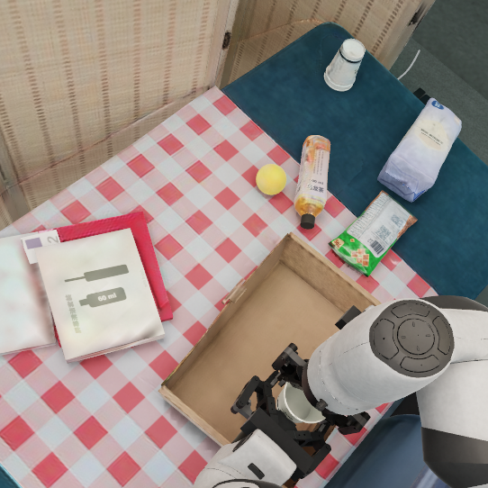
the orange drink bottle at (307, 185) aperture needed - 5.9 cm
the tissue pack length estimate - 21.5 cm
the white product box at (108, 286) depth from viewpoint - 93.6 cm
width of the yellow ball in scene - 6.1 cm
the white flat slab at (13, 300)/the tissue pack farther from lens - the tissue pack
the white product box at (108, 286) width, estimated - 16.7 cm
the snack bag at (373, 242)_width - 9.2 cm
